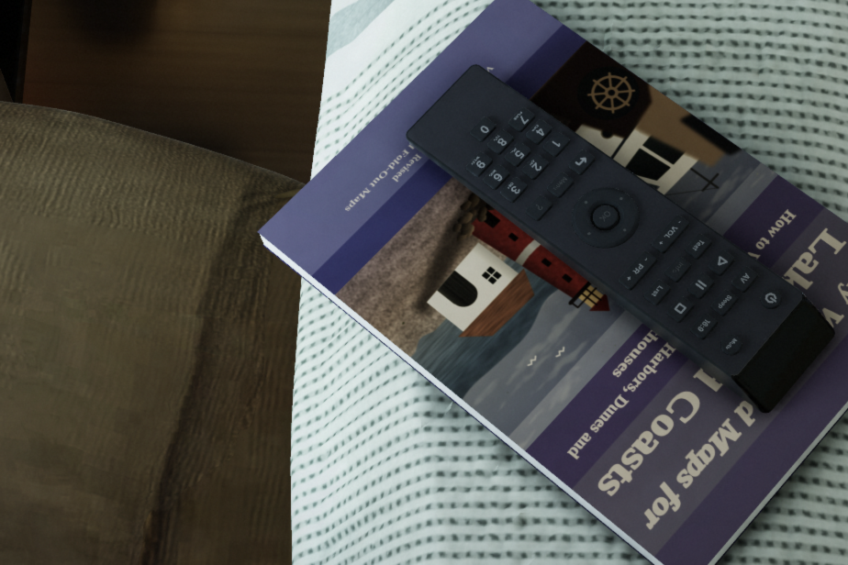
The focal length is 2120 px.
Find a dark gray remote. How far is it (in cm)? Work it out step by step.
Pixel: (763, 339)
Opposite edges: (444, 93), (804, 371)
Size in the image = √((804 − 444)² + (371 − 93)²) = 455 px
Real size ≈ 18.8 cm
Distance = focal length × real size / size in the image = 2120 × 18.8 / 455 = 87.6 cm
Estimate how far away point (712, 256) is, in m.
0.831
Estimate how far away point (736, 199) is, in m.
0.859
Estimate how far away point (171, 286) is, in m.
1.064
